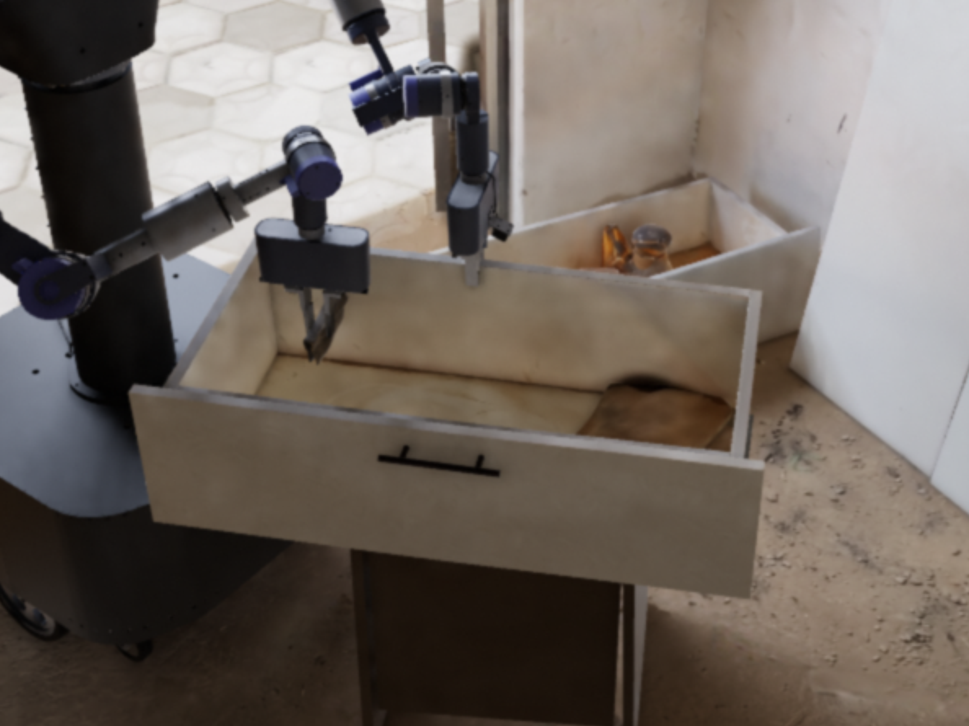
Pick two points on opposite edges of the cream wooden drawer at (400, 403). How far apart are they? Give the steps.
Real size ≈ 78.5 cm
Edges: (168, 377), (750, 444)
Size in the image = √((750 − 168)² + (444 − 377)²) = 586 px
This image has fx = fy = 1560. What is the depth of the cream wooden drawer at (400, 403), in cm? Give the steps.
Distance from the camera = focal length × real size ÷ size in the image = 1560 × 78.5 ÷ 586 = 209.0 cm
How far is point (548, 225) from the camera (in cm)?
344.9
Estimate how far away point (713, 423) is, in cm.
233.5
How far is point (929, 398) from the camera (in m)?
3.06
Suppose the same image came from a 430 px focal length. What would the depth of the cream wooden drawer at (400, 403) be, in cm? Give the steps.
Distance from the camera = focal length × real size ÷ size in the image = 430 × 78.5 ÷ 586 = 57.6 cm
